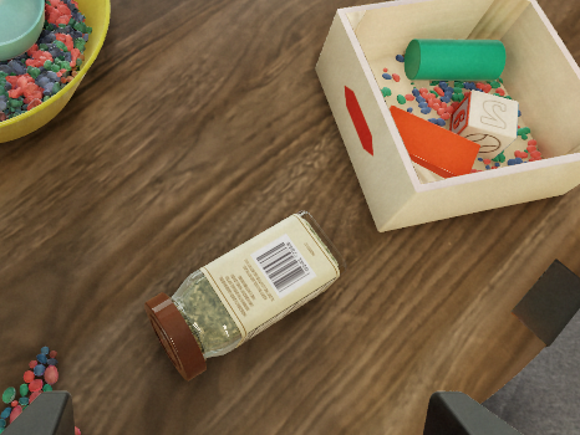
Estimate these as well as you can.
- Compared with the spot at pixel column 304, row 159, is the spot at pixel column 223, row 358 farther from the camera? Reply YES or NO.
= NO
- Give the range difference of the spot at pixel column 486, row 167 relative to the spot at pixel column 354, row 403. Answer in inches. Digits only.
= 2.7
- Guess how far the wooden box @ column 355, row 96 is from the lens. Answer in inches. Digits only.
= 14.6
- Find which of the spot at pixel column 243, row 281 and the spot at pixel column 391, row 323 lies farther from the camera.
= spot at pixel column 391, row 323
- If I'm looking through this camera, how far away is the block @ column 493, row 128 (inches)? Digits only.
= 15.2
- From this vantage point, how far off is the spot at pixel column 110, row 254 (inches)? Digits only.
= 13.4
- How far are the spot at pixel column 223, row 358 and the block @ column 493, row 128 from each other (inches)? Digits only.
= 8.7
